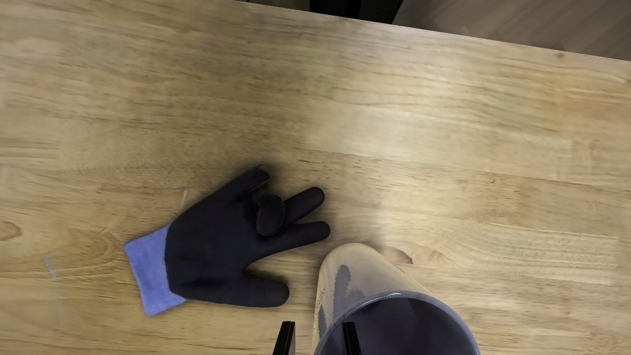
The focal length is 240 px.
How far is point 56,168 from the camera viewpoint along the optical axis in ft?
0.788

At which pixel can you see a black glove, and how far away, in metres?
(216, 231), 0.227 metres

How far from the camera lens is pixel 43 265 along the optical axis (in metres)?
0.238

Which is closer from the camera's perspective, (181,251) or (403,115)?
(181,251)

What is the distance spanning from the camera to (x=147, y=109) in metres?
0.242

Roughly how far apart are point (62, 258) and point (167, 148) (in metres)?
0.139

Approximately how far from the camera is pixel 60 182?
9.45 inches

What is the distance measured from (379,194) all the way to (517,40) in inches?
45.69

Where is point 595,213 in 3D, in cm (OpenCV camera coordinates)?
(29.5, 3.8, 24.5)

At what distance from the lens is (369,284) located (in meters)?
0.129

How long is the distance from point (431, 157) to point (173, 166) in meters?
0.255

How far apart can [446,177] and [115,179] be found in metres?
0.324

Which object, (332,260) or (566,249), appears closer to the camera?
(332,260)

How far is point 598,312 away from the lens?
24.4cm

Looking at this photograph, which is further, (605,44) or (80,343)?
(605,44)

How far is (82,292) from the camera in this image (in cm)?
23.8

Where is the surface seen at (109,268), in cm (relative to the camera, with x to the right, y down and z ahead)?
(-19.3, 8.6, 23.9)

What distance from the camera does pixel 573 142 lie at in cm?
24.7
